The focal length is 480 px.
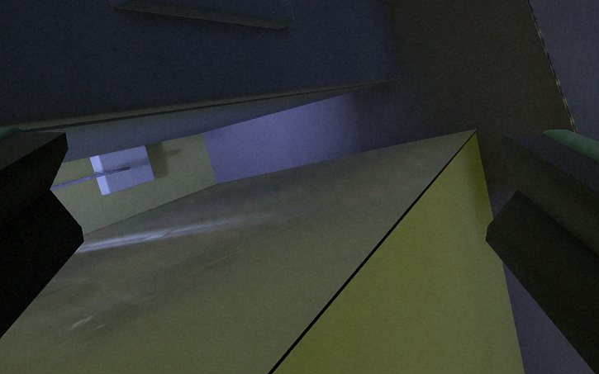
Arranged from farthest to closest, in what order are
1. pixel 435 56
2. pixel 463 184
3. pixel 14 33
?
1. pixel 435 56
2. pixel 463 184
3. pixel 14 33

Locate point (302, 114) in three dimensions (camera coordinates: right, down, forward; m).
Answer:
(0.007, -0.150, 0.986)

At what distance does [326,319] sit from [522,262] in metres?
0.173

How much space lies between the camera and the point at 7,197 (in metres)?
0.068

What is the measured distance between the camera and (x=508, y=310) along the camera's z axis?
33.46 inches

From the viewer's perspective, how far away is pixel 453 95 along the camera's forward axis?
0.851m

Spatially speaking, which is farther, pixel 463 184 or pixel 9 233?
pixel 463 184

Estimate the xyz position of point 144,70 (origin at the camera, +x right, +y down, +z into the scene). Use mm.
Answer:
(-91, -68, 282)

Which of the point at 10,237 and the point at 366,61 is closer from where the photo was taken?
the point at 10,237

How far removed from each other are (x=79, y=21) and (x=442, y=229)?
385mm

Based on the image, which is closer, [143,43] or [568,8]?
[143,43]

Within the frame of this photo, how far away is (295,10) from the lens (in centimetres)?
48.0

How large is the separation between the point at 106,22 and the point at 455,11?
70.2cm

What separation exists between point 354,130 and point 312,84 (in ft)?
1.528

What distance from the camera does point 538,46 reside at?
777 mm

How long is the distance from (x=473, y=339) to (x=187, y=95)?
1.392 ft

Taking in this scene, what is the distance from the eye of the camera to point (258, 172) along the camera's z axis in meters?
1.066

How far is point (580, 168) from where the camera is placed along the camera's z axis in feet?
0.221

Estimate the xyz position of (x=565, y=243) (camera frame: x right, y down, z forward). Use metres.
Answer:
(0.040, 0.009, 0.072)

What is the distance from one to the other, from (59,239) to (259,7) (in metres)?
0.327

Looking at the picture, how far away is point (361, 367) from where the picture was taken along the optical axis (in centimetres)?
26.8

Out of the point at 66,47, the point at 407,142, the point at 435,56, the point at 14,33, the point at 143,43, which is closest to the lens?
the point at 14,33

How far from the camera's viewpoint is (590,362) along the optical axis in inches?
2.37
